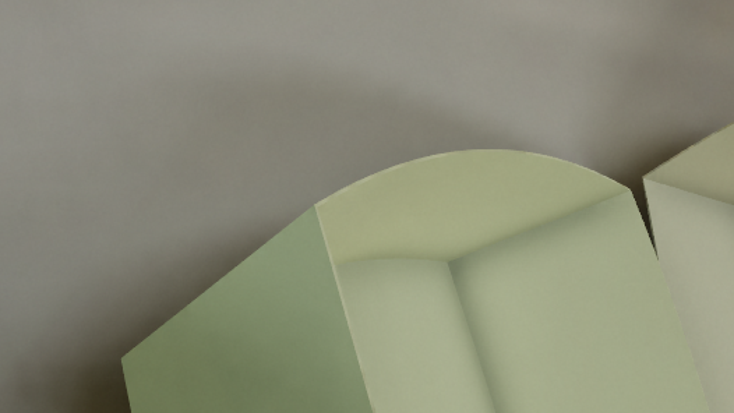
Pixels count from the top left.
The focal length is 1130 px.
From the lens, the point at (119, 96) is about 21 cm away.
The Euclidean distance from the point at (503, 183) to the point at (681, 275) measures 6 cm.
Measured from the camera, the point at (328, 16) is 23 cm away.
From the look of it, the point at (662, 300) is 21 cm from the camera.
Looking at the point at (503, 183) and the point at (681, 275), the camera sits closer to the point at (503, 183).
Along the camera's viewing axis, the point at (143, 24) is 22 cm out.
Relative to the camera, the point at (709, 172) sits at a depth of 22 cm.
The 3D distance between the point at (709, 172) and the point at (328, 16) comes to 8 cm.
